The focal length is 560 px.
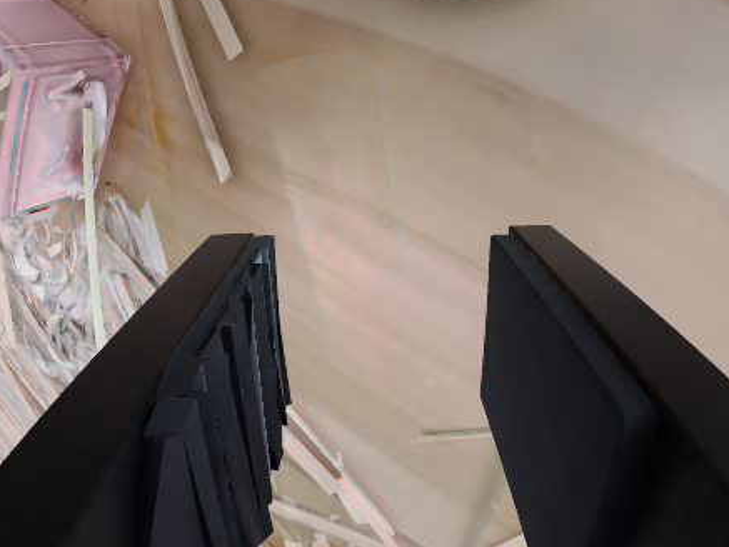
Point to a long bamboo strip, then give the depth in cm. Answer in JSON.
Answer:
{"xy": [202, 114], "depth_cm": 22.4}

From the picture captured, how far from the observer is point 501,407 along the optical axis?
0.071 metres

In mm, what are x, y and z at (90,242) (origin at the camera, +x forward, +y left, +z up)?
(256, 137, 16)

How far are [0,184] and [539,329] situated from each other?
0.833 ft

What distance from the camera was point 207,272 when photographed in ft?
0.203

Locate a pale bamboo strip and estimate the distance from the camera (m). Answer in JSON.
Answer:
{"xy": [97, 304], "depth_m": 0.263}

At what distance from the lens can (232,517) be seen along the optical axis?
0.045 metres

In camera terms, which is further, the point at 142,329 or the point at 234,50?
the point at 234,50

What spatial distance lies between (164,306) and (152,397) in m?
0.017

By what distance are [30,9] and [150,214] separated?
5.34 inches

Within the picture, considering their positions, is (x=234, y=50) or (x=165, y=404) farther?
(x=234, y=50)

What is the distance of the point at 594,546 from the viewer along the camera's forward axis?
0.127ft

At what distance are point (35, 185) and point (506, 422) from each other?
0.262 meters

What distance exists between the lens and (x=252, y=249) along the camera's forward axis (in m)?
0.070

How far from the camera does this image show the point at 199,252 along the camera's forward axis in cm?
6.9

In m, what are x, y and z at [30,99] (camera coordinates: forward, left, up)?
(0.207, 0.146, 0.079)

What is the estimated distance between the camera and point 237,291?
0.058 metres

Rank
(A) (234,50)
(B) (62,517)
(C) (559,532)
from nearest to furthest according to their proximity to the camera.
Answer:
(B) (62,517), (C) (559,532), (A) (234,50)

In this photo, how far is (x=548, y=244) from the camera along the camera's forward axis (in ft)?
0.225
